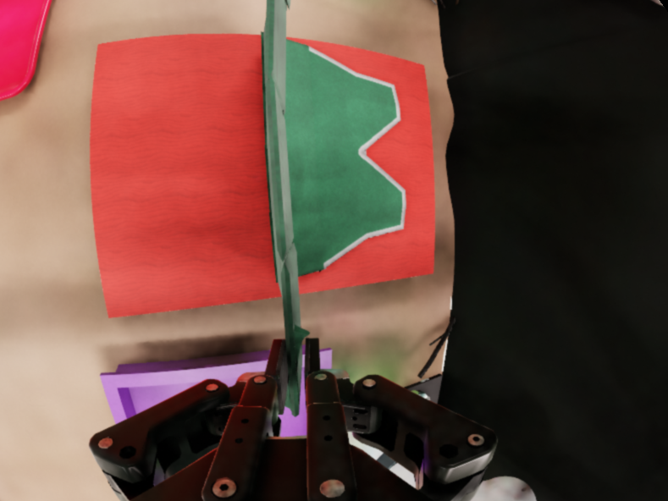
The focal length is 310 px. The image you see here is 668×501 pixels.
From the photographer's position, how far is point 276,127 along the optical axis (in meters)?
0.131

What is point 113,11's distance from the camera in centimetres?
29.3

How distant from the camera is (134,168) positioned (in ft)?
0.986

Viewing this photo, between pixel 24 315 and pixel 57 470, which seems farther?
pixel 57 470

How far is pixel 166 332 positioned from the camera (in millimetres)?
406

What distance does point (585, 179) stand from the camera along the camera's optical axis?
34.6 centimetres

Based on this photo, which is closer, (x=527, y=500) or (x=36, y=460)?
(x=527, y=500)

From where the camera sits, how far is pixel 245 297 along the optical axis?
380mm

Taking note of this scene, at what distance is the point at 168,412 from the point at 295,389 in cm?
7.2

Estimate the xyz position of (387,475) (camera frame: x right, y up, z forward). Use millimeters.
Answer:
(16, -60, 67)

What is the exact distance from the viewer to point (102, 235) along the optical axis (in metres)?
0.293

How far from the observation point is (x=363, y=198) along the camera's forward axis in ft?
1.404

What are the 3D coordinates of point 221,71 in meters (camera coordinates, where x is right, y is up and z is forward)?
(-0.135, 0.229, 0.327)

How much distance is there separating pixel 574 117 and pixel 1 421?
3.692 ft

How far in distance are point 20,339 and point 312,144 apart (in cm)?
55.2

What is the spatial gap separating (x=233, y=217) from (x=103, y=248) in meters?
0.167

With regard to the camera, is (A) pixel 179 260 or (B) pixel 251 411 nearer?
(B) pixel 251 411

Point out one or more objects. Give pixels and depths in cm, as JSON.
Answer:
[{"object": "green sheet", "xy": [311, 109], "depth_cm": 37.8}, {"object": "red tray", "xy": [15, 77], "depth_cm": 23.6}]
